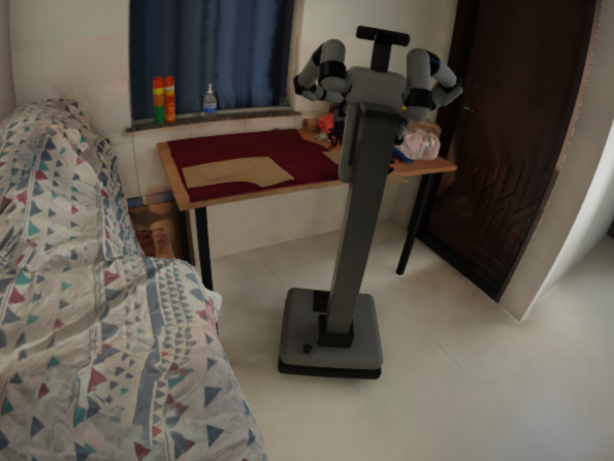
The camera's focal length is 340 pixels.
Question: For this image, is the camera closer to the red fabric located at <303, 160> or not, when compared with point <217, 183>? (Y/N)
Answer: N

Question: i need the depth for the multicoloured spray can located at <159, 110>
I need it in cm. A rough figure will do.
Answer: 155cm

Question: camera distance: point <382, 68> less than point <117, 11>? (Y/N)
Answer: Y

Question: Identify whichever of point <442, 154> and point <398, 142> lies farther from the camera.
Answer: point <442, 154>

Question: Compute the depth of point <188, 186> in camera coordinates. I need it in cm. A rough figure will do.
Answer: 123cm

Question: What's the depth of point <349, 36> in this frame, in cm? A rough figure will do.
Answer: 184cm

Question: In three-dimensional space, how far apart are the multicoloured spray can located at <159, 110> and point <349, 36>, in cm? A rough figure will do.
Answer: 120cm

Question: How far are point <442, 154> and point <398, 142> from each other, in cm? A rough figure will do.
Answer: 129cm

